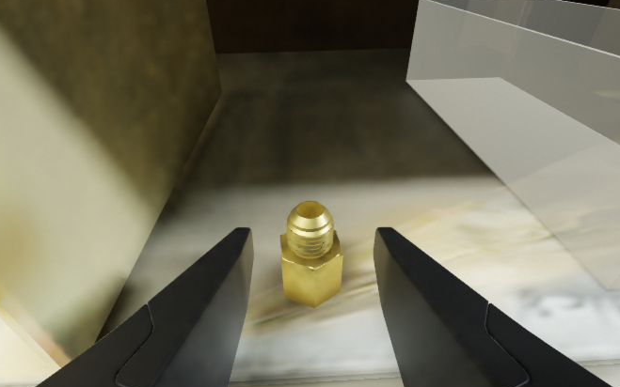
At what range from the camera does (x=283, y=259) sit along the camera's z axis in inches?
3.72

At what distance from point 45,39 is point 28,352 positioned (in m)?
0.083

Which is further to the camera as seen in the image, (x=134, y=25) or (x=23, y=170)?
(x=134, y=25)

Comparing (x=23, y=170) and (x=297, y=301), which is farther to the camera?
(x=297, y=301)

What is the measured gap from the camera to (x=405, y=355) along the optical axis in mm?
69

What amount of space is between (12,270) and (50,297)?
0.013 meters

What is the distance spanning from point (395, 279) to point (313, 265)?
27mm

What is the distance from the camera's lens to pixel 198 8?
20.7 centimetres

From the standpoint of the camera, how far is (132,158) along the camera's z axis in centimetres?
11.7

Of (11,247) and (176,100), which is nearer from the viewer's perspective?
(11,247)

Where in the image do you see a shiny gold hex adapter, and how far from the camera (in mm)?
[318, 264], 93 mm

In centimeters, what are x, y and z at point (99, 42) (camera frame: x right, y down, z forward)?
(-6.6, -4.7, 9.9)

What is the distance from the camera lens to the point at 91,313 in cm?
9.2

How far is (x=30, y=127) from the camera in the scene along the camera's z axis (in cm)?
7.2

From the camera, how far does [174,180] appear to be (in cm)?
15.6

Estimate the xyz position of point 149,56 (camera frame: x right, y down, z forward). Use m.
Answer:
(-0.067, -0.057, 0.133)

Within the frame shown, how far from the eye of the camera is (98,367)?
43mm

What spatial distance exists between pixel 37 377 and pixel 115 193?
0.053 m
